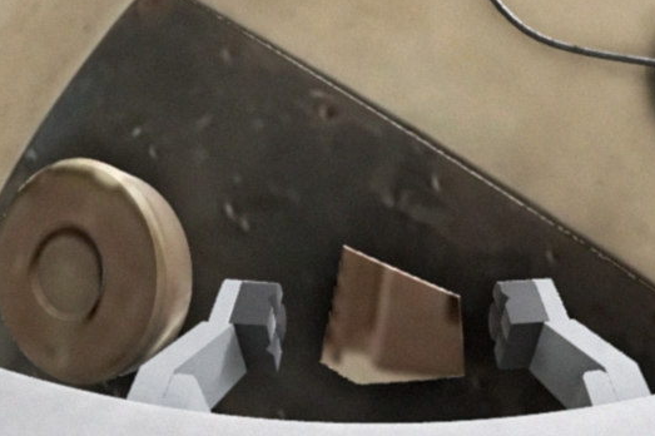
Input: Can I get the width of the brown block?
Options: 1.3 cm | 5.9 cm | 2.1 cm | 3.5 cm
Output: 3.5 cm
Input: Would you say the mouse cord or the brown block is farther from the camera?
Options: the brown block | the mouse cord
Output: the mouse cord
